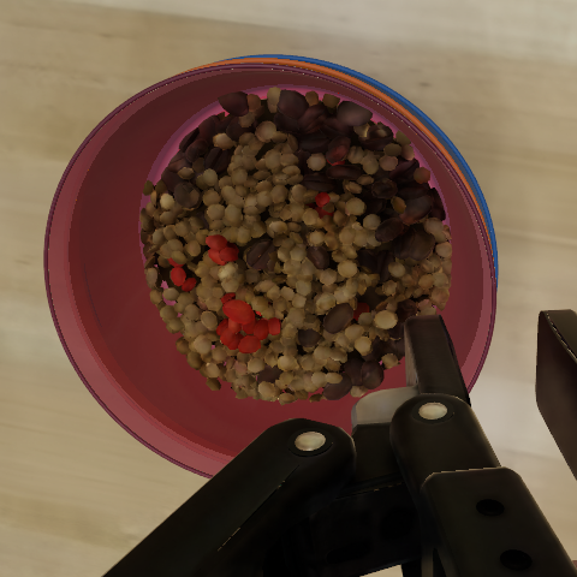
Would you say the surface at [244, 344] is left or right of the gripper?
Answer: left
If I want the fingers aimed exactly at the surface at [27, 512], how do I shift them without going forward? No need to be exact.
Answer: left 15 cm, down 13 cm
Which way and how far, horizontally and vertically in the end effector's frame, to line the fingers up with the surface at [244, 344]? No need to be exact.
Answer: left 6 cm, down 3 cm
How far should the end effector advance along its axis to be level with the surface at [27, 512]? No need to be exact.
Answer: 14 cm
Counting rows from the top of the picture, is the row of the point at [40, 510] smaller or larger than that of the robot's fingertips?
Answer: larger
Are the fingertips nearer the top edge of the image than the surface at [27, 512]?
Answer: yes
